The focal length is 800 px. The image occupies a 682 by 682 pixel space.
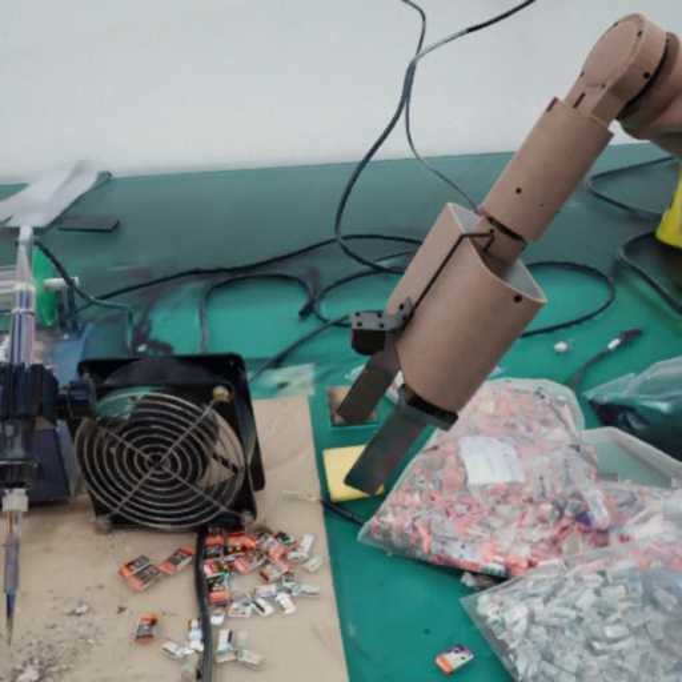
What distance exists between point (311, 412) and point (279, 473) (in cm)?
10.3

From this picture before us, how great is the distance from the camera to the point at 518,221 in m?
0.524

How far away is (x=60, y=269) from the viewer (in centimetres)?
59.6

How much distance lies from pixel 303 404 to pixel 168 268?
407 millimetres

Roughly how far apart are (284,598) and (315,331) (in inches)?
15.05

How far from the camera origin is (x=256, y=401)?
726 millimetres

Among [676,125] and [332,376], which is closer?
[676,125]

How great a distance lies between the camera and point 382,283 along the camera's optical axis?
0.981 meters

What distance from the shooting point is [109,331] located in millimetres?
887

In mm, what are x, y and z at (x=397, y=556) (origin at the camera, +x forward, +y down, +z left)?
(557, 150, -39)

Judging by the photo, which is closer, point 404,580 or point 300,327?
point 404,580

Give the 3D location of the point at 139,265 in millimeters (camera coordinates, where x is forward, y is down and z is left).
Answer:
(1058, -99, 267)

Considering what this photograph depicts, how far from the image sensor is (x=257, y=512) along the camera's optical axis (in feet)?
1.872

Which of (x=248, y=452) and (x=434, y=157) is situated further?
(x=434, y=157)

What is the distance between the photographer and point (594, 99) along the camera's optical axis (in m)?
0.495

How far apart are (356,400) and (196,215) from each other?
0.672 metres

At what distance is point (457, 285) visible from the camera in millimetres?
516

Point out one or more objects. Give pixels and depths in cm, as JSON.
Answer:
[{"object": "black cooling fan", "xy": [201, 448], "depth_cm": 54.3}, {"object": "black cable", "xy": [345, 195], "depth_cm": 80.8}]
